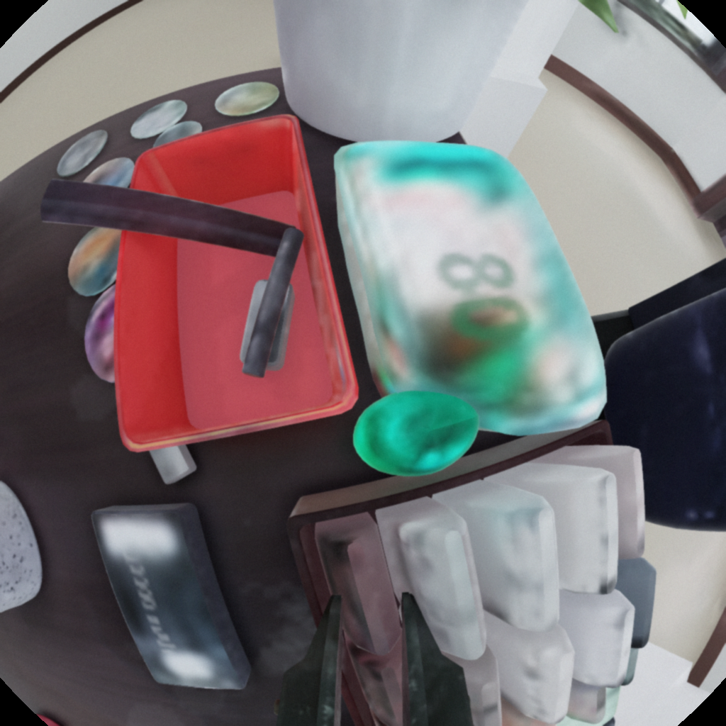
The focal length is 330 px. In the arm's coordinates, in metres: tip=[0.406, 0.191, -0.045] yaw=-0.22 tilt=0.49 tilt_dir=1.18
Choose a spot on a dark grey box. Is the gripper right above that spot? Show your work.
Dark grey box: at (140, 540)
Spot straight below the gripper: (360, 553)
Gap right in the picture ≈ -0.103 m
Gap up in the picture ≈ 0.002 m
Picture right, in the arm's axes = (cos(yaw), sin(yaw)) = (cos(-0.22), sin(-0.22)) = (0.976, -0.218)
Picture up, in the arm's axes = (-sin(yaw), cos(yaw)) = (0.218, 0.976)
Move = gap right × picture right + gap up × picture up = -0.103 × (0.976, -0.218) + 0.002 × (0.218, 0.976) = (-0.100, 0.024) m
New position = tip + move = (0.406, 0.191) + (-0.100, 0.024) = (0.306, 0.215) m
Distance to move = √((-0.100)² + 0.024²) = 0.103 m
Lined up (within 0.02 m)? 0.103 ≥ 0.02, so no
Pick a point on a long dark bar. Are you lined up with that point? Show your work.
Long dark bar: at (223, 220)
Spot straight below the gripper: (360, 553)
Gap right in the picture ≈ -0.065 m
Gap up in the picture ≈ 0.148 m
Picture right, in the arm's axes = (cos(yaw), sin(yaw)) = (cos(-0.22), sin(-0.22)) = (0.976, -0.218)
Picture up, in the arm's axes = (-sin(yaw), cos(yaw)) = (0.218, 0.976)
Move = gap right × picture right + gap up × picture up = -0.065 × (0.976, -0.218) + 0.148 × (0.218, 0.976) = (-0.031, 0.159) m
New position = tip + move = (0.406, 0.191) + (-0.031, 0.159) = (0.375, 0.350) m
Distance to move = √((-0.031)² + 0.159²) = 0.162 m
Lined up (within 0.02 m)? 0.162 ≥ 0.02, so no
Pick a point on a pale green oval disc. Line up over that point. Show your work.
Pale green oval disc: at (251, 94)
Spot straight below the gripper: (360, 553)
Gap right in the picture ≈ -0.092 m
Gap up in the picture ≈ 0.319 m
Picture right, in the arm's axes = (cos(yaw), sin(yaw)) = (cos(-0.22), sin(-0.22)) = (0.976, -0.218)
Picture up, in the arm's axes = (-sin(yaw), cos(yaw)) = (0.218, 0.976)
Move = gap right × picture right + gap up × picture up = -0.092 × (0.976, -0.218) + 0.319 × (0.218, 0.976) = (-0.020, 0.331) m
New position = tip + move = (0.406, 0.191) + (-0.020, 0.331) = (0.386, 0.522) m
Distance to move = √((-0.020)² + 0.331²) = 0.332 m
Lined up before the move (within 0.02 m)? 0.332 ≥ 0.02, so no
